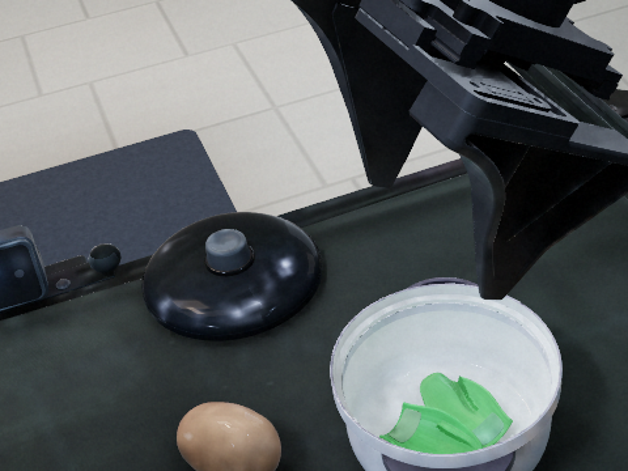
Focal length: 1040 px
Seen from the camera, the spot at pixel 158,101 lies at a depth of 2.30m.
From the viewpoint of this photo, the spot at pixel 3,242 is 0.65m away.
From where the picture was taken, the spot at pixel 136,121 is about 2.25m away.
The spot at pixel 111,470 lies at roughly 0.57m from the camera.
